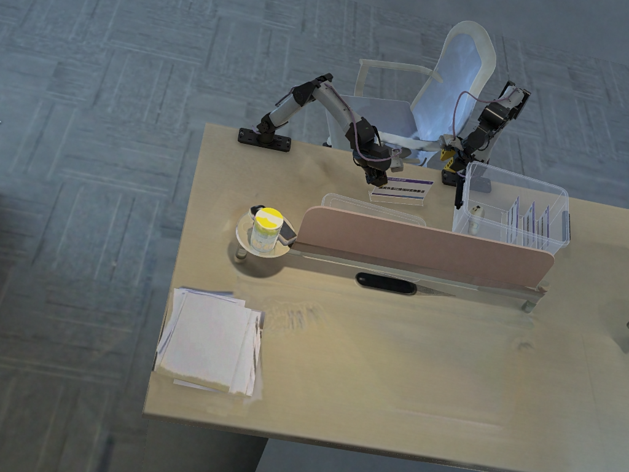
Input: Which would the camera see as farther away: point (229, 387) or the clear name plate holder at (510, 216)?
A) the clear name plate holder at (510, 216)
B) point (229, 387)
Output: A) the clear name plate holder at (510, 216)
Input: Checking: how far is the black cable grommet at (406, 287) from my camera right now?
A) 2.66 metres
B) 5.49 metres
Output: A) 2.66 metres
Input: Could you check which is nearer to the camera, point (402, 180) or point (413, 114)?
A) point (413, 114)
B) point (402, 180)
Output: B) point (402, 180)
